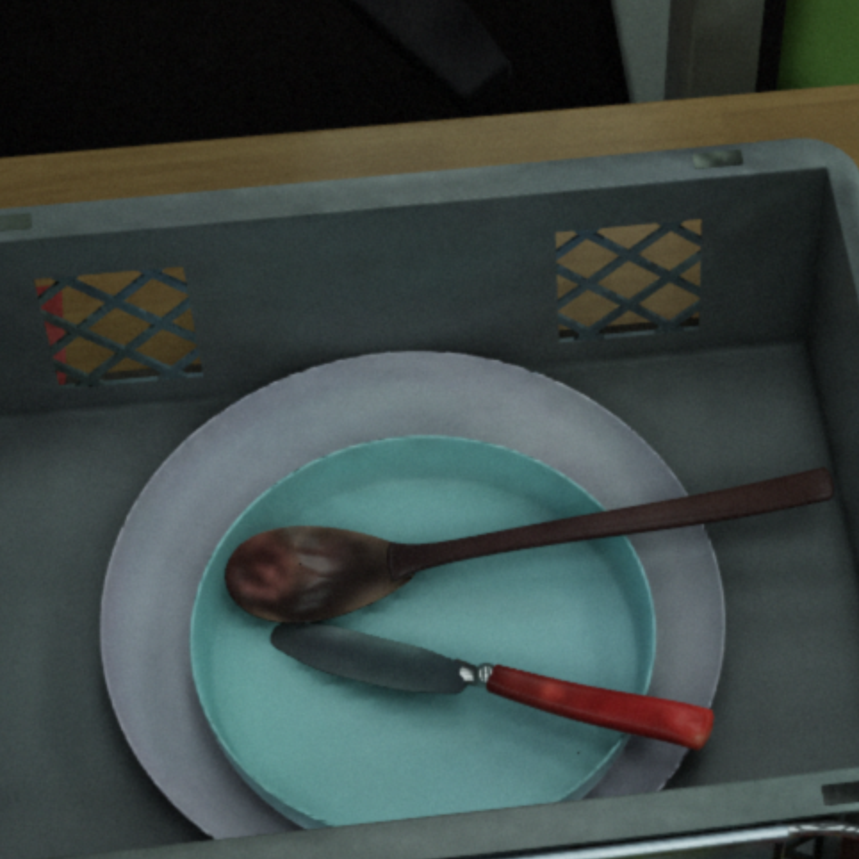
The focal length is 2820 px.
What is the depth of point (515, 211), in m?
1.13
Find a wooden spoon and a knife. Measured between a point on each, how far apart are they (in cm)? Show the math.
Wooden spoon: at (302, 576), depth ≈ 114.0 cm
Knife: at (425, 674), depth ≈ 110.1 cm
Gap in the image plane ≈ 6.1 cm
Depth gap = 114.0 − 110.1 = 3.9 cm
Total distance = √(gap in the image plane² + depth gap²) = √(6.1² + 3.9²) = 7.2 cm
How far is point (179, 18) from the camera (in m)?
2.35
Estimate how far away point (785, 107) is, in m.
1.31
